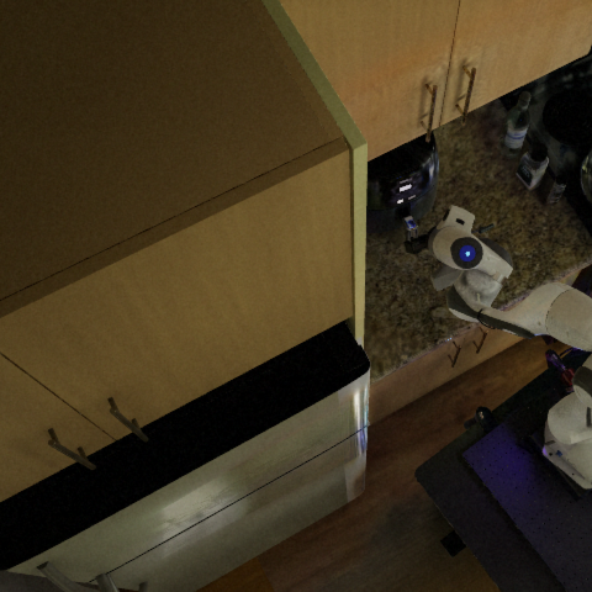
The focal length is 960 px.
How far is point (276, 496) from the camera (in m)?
2.325
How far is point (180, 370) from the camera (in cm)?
143.3
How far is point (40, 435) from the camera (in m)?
1.354
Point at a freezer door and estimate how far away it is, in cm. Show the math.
Pixel: (201, 453)
Edge pixels: (17, 572), (369, 385)
Span in pixels = sqrt((369 - 17)**2 + (572 - 385)**2) = 399 px
Physical span ~ 67.4 cm
Distance = focal length * physical span / span in pixels = 960 * 67.4 / 399 = 162.2 cm
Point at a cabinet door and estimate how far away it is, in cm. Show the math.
Pixel: (225, 302)
Edge pixels: (44, 384), (350, 238)
Span in pixels = sqrt((350 - 44)**2 + (384 - 238)**2) = 339 px
Physical span ~ 43.6 cm
Distance = focal length * physical span / span in pixels = 960 * 43.6 / 339 = 123.5 cm
